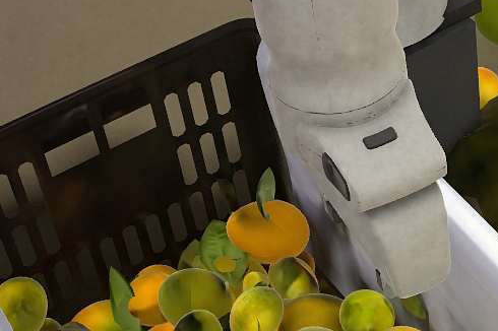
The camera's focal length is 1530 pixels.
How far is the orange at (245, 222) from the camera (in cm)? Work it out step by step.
Real size ~ 9.2 cm
Opposite edges: (199, 246), (287, 202)
Size in pixels = sqrt((287 - 199)**2 + (246 - 202)**2) = 98 px
Distance from the camera = focal length * real size / size in pixels = 1530 * 9.2 / 98 = 143.6 cm
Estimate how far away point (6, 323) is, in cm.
111.9
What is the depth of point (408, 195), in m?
0.940
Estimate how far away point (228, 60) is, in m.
1.359
